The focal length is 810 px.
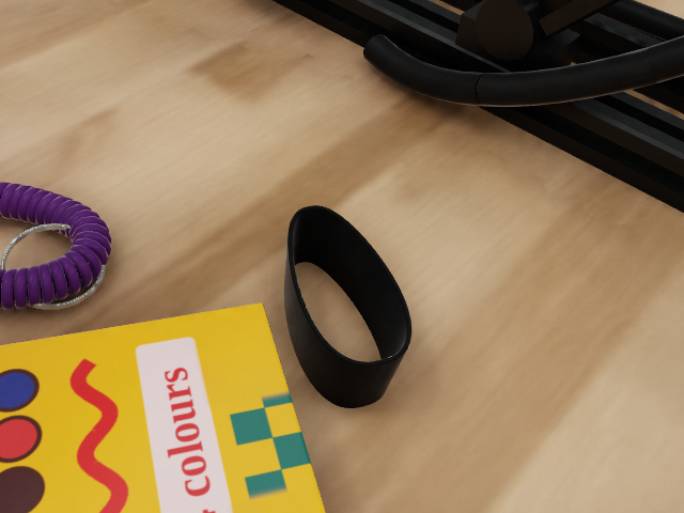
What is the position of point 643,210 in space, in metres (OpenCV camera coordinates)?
(0.099, -0.015, 0.265)

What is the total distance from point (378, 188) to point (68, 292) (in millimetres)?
101

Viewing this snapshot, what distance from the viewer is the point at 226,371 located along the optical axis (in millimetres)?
173

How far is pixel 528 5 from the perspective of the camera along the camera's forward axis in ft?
0.858

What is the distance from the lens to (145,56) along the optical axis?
0.301 m

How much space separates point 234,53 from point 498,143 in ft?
0.345

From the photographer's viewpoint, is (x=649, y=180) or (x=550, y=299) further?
(x=649, y=180)

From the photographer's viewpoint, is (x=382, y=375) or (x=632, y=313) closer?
(x=382, y=375)

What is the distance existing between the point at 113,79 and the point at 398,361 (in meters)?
0.162

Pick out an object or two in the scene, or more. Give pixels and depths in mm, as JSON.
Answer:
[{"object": "purple ring", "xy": [53, 273], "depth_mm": 210}, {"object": "black ring", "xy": [377, 306], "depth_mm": 213}]

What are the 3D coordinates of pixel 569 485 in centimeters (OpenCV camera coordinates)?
(5.4, 5.4, 19.2)

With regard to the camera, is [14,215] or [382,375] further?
[14,215]

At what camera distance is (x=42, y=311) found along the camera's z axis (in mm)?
214

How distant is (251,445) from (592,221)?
0.147m

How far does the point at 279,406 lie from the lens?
6.60 inches

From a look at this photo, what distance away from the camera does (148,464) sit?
15.6 cm

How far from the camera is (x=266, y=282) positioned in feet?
0.750

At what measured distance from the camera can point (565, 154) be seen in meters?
0.282
